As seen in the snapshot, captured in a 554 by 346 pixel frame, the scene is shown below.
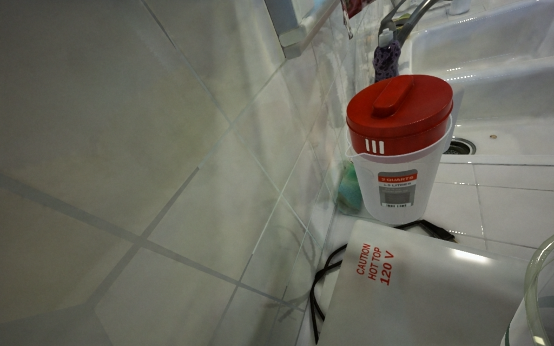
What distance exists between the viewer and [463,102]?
0.650 metres

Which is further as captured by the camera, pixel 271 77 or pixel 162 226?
pixel 271 77

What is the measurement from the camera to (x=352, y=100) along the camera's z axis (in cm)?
29.0

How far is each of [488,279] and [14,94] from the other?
295 mm

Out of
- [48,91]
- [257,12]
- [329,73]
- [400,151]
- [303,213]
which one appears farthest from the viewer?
[329,73]

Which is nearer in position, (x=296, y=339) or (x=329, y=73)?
(x=296, y=339)

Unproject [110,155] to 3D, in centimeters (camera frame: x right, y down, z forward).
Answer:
(-8.9, -0.9, 10.2)

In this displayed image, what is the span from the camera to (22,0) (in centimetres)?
7.7

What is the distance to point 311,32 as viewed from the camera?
0.801 feet

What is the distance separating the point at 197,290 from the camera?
15.1 centimetres

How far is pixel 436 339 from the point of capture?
134 millimetres

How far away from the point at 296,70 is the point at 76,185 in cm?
25.5

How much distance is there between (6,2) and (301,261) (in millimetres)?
346

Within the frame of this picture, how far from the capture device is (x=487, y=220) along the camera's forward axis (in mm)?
327

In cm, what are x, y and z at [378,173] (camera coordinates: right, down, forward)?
(15.1, 0.1, 28.1)

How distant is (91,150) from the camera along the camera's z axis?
9.6 centimetres

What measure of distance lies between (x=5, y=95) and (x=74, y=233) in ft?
0.206
